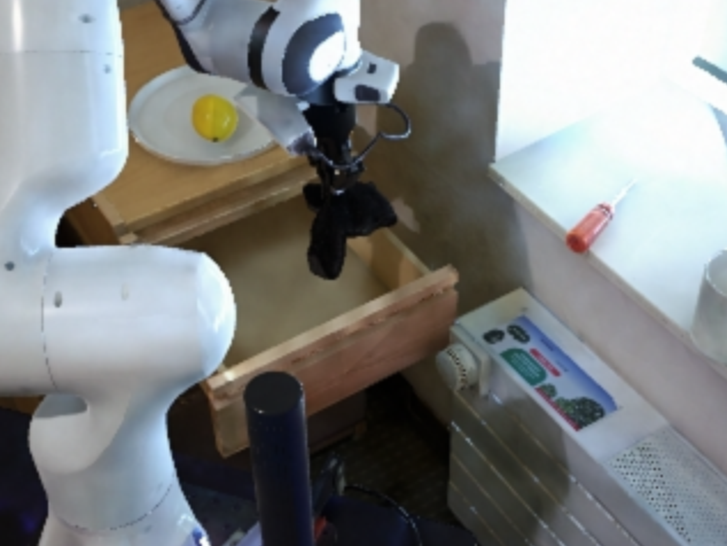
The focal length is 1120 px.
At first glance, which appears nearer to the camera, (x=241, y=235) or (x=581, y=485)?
(x=581, y=485)

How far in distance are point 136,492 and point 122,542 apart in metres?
0.055

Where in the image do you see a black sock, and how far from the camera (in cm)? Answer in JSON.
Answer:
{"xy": [329, 221], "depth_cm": 151.2}

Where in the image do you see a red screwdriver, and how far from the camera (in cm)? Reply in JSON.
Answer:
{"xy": [585, 232], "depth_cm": 140.4}

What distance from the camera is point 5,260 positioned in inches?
30.81

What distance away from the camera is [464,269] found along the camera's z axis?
5.821 feet

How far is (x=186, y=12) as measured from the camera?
1203 millimetres

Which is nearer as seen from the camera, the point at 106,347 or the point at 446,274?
the point at 106,347

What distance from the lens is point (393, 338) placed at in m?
1.571

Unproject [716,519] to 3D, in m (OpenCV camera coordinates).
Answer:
(0.418, 0.292, 1.327)

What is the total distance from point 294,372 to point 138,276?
2.358 ft

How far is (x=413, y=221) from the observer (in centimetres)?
186.6

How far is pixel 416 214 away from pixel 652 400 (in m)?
0.553

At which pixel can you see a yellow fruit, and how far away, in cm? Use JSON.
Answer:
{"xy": [221, 115], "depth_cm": 164.2}

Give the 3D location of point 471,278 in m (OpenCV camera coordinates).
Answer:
(0.170, 0.009, 1.766)

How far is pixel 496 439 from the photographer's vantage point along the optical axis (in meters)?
1.618

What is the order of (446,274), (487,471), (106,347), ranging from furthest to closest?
(487,471), (446,274), (106,347)

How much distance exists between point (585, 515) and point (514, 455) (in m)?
0.152

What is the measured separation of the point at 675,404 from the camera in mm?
1415

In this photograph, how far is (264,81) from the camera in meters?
1.240
